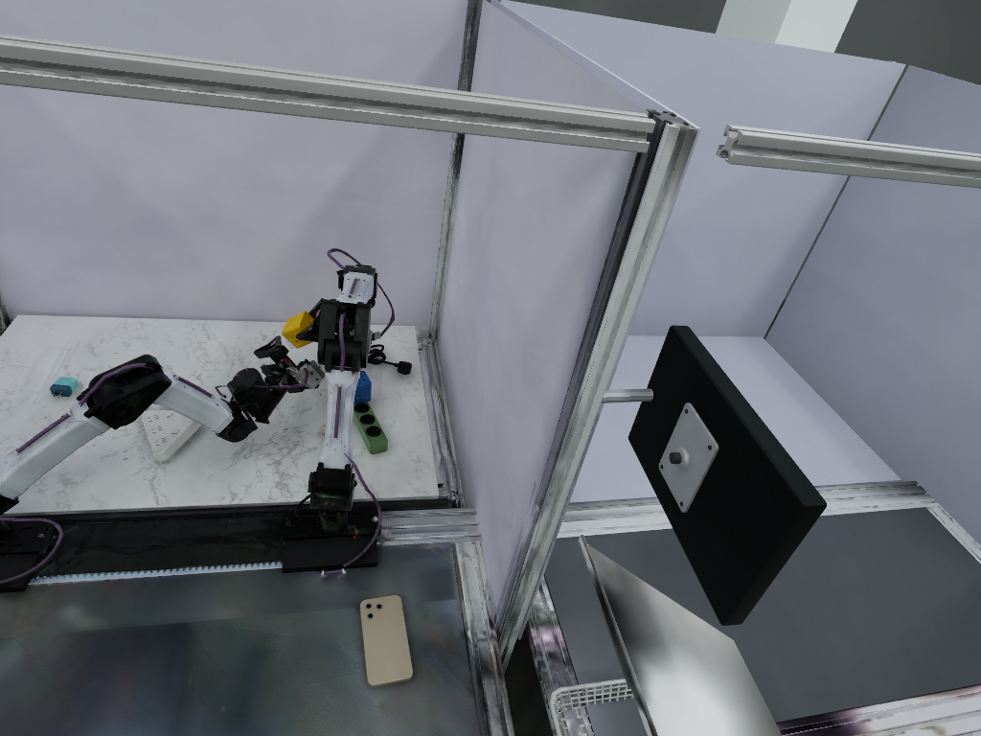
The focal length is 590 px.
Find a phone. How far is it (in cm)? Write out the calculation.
Position in the image: (395, 654)
Edge pixels: (377, 598), (391, 684)
Size in the image = √((391 - 377)² + (684 - 598)²) = 87 px
Physical size ≈ 15.8 cm
Distance from the camera = focal length · physical size / size in the image = 590 · 15.8 / 87 = 107.1 cm
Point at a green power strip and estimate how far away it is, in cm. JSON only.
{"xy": [373, 439], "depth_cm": 141.9}
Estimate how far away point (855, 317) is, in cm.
183.7
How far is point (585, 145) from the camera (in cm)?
55.2
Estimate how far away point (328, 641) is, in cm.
104.2
